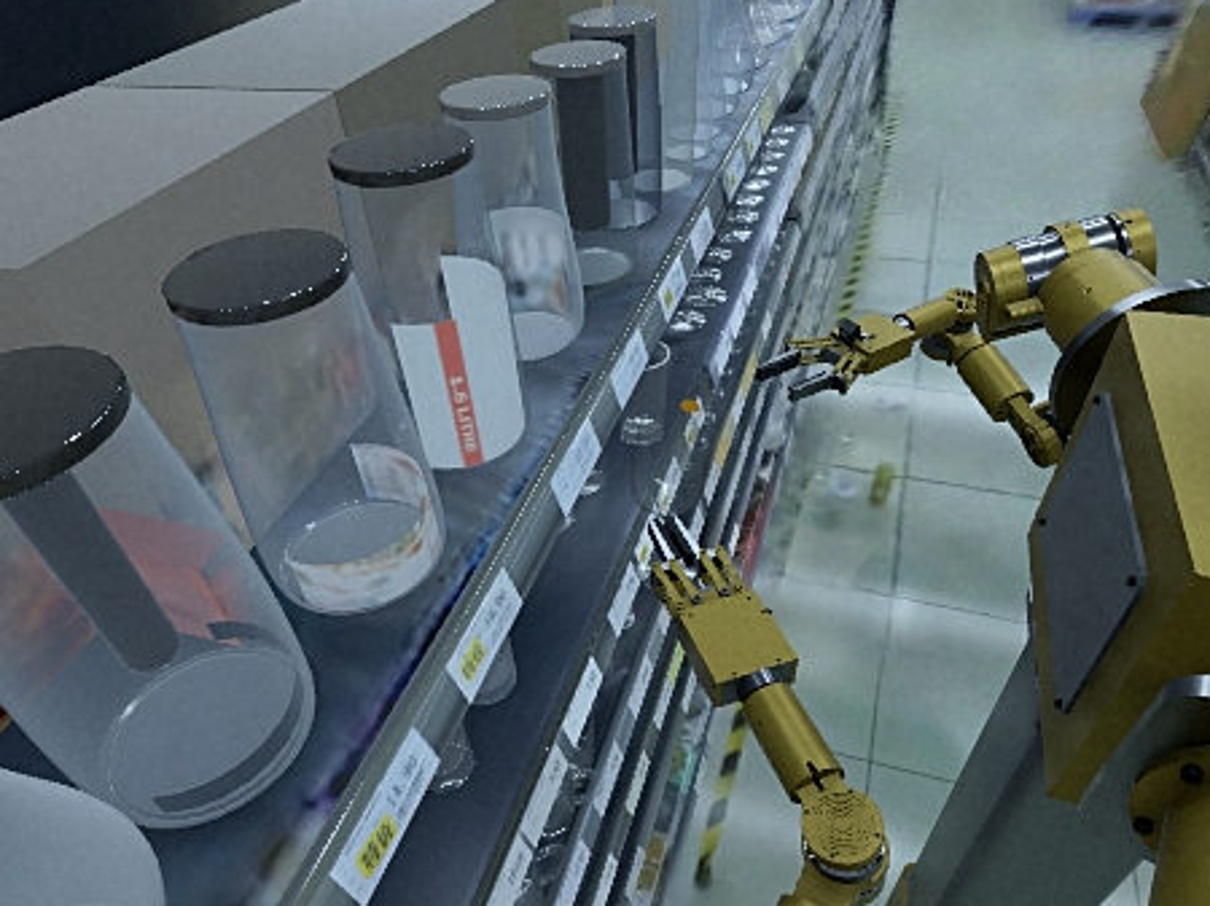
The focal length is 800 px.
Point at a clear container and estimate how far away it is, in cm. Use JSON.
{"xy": [302, 375], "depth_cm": 42.1}
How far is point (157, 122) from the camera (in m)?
0.563
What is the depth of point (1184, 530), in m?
0.467
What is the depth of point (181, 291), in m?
0.409
